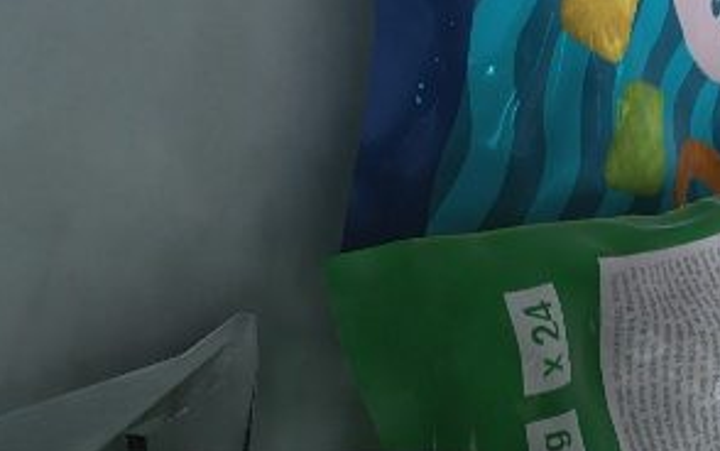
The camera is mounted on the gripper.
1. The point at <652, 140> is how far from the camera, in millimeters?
Approx. 233 mm.
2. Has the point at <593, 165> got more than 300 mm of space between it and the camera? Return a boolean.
False
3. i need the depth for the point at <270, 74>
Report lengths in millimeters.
Approx. 205 mm.
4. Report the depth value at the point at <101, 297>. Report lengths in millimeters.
Approx. 182 mm.
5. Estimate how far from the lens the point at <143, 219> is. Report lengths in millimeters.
Approx. 187 mm.
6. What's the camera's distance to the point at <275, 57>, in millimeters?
Approx. 205 mm.
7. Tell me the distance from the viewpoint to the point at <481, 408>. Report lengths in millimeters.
Approx. 189 mm.
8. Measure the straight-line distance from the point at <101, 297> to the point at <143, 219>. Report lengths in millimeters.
Approx. 14 mm.
